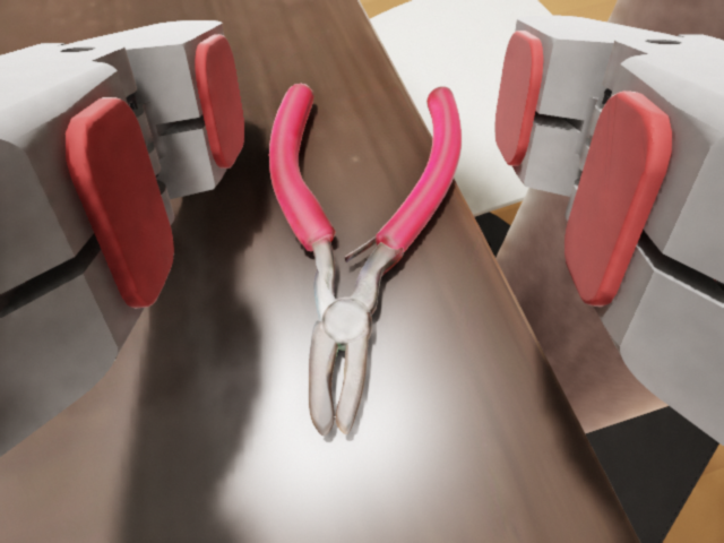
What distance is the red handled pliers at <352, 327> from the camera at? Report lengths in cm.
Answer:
11.3
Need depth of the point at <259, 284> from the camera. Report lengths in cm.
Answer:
13.0
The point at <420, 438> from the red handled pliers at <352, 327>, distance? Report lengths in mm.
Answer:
32
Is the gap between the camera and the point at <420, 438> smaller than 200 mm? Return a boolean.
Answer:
true
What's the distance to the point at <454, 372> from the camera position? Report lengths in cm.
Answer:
11.6
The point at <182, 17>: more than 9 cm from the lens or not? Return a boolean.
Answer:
true
